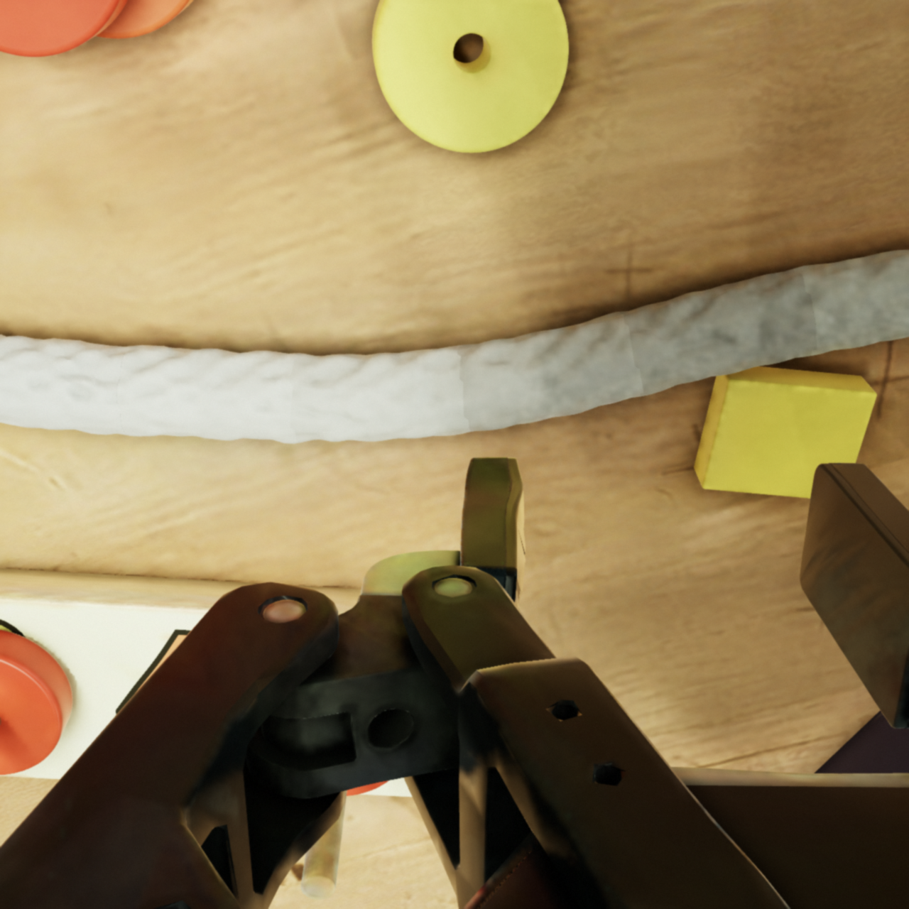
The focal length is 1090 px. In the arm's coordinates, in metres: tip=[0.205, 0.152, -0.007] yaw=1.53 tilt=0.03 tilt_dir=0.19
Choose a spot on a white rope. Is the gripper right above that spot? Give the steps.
White rope: pixel (495, 369)
Going straight down, the gripper lands at: (612, 370)
Gap right in the picture ≈ -0.024 m
Gap up in the picture ≈ -0.001 m
Picture right, in the arm's axes = (cos(yaw), sin(yaw)) = (cos(1.53), sin(1.53)) = (0.041, 0.999)
Picture up, in the arm's axes = (-sin(yaw), cos(yaw)) = (-0.999, 0.041)
Move = gap right · picture right + gap up · picture up = -0.024 · (0.041, 0.999) + (-0.001) · (-0.999, 0.041) = (0.000, -0.024) m
Goal = tip + move = (0.205, 0.152) + (0.000, -0.024) = (0.205, 0.128) m
Length of the move = √(0.000² + (-0.024)²) = 0.024 m
Lined up (within 0.02 m)? 0.024 ≥ 0.02, so no
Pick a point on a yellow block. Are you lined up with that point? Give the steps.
Yellow block: pixel (783, 431)
Going straight down, the gripper lands at: (612, 370)
Gap right in the picture ≈ 0.038 m
Gap up in the picture ≈ -0.015 m
Picture right, in the arm's axes = (cos(yaw), sin(yaw)) = (cos(1.53), sin(1.53)) = (0.041, 0.999)
Picture up, in the arm's axes = (-sin(yaw), cos(yaw)) = (-0.999, 0.041)
Move = gap right · picture right + gap up · picture up = 0.038 · (0.041, 0.999) + (-0.015) · (-0.999, 0.041) = (0.017, 0.037) m
Goal = tip + move = (0.205, 0.152) + (0.017, 0.037) = (0.222, 0.189) m
Length of the move = √(0.017² + 0.037²) = 0.041 m
Lined up (within 0.02 m)? 0.041 ≥ 0.02, so no
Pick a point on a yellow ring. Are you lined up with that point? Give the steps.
Yellow ring: pixel (408, 72)
Going straight down, the gripper lands at: (612, 370)
Gap right in the picture ≈ -0.041 m
Gap up in the picture ≈ 0.056 m
Picture right, in the arm's axes = (cos(yaw), sin(yaw)) = (cos(1.53), sin(1.53)) = (0.041, 0.999)
Picture up, in the arm's axes = (-sin(yaw), cos(yaw)) = (-0.999, 0.041)
Move = gap right · picture right + gap up · picture up = -0.041 · (0.041, 0.999) + 0.056 · (-0.999, 0.041) = (-0.058, -0.039) m
Goal = tip + move = (0.205, 0.152) + (-0.058, -0.039) = (0.147, 0.113) m
Length of the move = √((-0.058)² + (-0.039)²) = 0.070 m
Lined up (within 0.02 m)? 0.070 ≥ 0.02, so no
